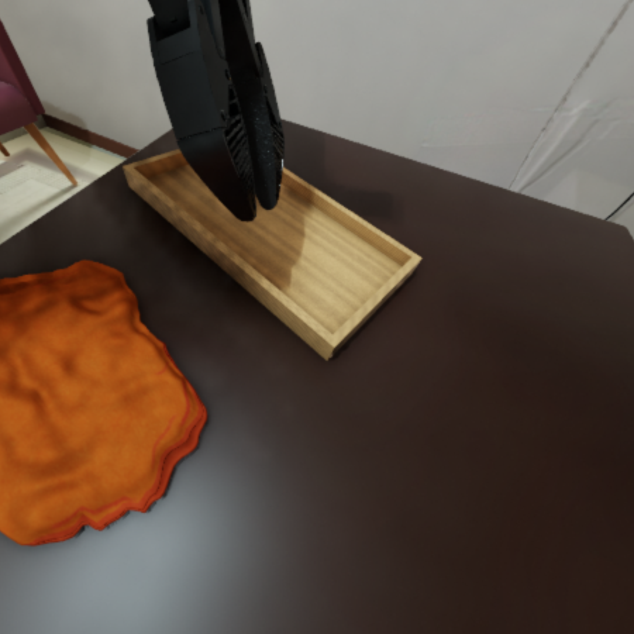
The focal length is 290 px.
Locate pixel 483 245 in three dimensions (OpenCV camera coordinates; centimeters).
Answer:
(21.0, -9.2, 38.1)

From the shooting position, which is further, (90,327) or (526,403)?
(526,403)

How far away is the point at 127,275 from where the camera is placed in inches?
9.99

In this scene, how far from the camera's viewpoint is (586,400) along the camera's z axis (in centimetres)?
27.9

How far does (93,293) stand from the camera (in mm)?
231

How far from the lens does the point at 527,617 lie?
18.5cm

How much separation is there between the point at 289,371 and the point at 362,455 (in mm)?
80

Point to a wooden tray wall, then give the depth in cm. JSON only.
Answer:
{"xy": [166, 161], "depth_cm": 32.4}

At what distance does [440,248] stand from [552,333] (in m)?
0.144

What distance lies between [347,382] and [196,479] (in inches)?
4.92

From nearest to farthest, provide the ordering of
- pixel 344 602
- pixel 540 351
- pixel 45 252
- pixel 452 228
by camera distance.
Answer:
pixel 344 602 < pixel 45 252 < pixel 540 351 < pixel 452 228

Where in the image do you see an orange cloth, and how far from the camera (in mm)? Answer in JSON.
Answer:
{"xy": [64, 367], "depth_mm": 196}

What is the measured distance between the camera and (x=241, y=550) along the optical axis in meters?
0.172

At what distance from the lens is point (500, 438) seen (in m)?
0.242

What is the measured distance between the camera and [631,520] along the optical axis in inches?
8.99

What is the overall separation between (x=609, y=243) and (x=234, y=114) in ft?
1.799

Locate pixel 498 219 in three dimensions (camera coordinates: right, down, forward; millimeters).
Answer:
(254, -141, 424)

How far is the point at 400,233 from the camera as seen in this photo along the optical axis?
14.32 inches

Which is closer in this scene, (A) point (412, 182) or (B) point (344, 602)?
(B) point (344, 602)
